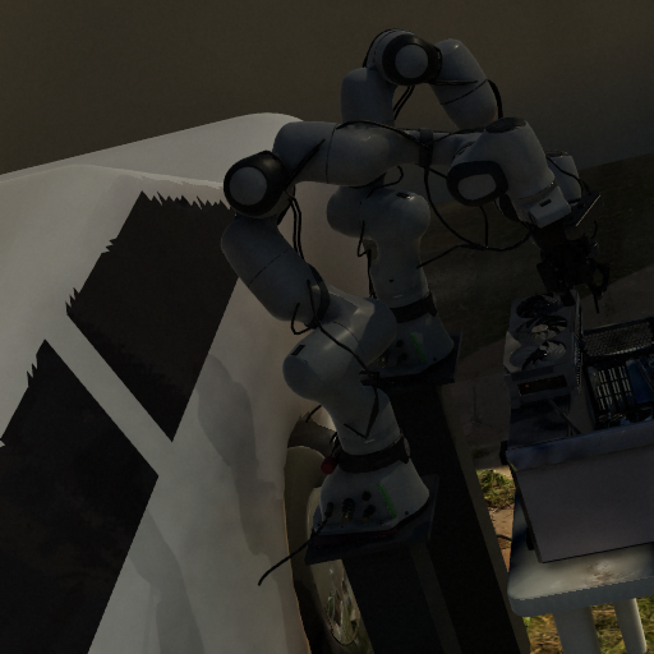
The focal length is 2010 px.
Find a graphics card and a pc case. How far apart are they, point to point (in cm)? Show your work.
Graphics card: pixel (529, 353), depth ~ 374.1 cm
Pc case: pixel (533, 417), depth ~ 366.5 cm
Difference across the image ~ 11.5 cm
Depth difference = 374.1 - 366.5 = 7.6 cm
Distance = sqrt(difference across the image**2 + depth difference**2) = sqrt(11.5**2 + 7.6**2) = 13.8 cm
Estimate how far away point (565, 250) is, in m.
3.591
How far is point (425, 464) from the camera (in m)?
4.342
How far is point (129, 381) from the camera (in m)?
3.895
